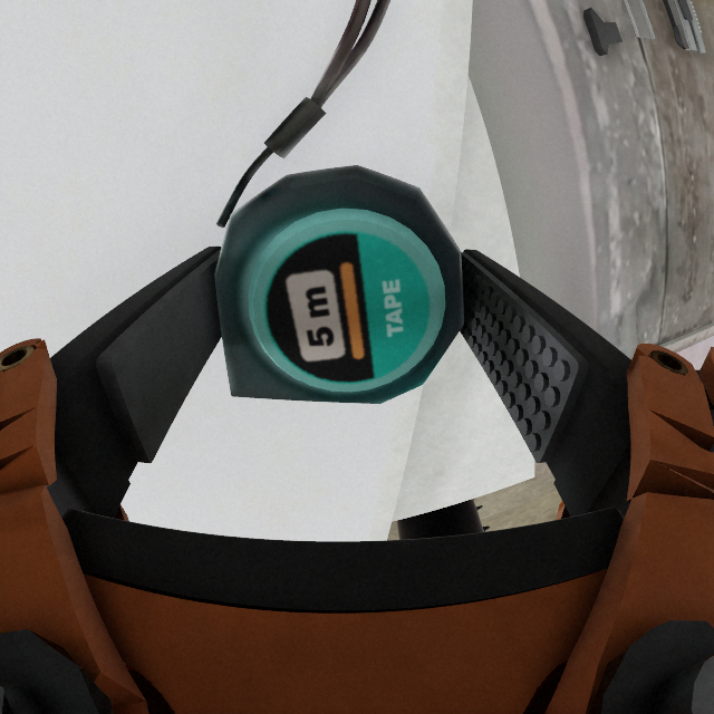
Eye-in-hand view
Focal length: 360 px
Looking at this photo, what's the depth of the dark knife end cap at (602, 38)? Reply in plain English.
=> The depth at the dark knife end cap at (602, 38) is 12.7 cm.
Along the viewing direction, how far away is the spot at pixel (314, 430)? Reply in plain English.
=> The range from the camera to the spot at pixel (314, 430) is 20.7 cm.
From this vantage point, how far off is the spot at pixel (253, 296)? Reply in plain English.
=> Measured from the camera, the spot at pixel (253, 296) is 7.8 cm away.
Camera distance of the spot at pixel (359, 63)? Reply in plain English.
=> The spot at pixel (359, 63) lies at roughly 11.4 cm from the camera.
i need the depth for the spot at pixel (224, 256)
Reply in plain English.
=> The distance between the camera and the spot at pixel (224, 256) comes out to 7.7 cm.
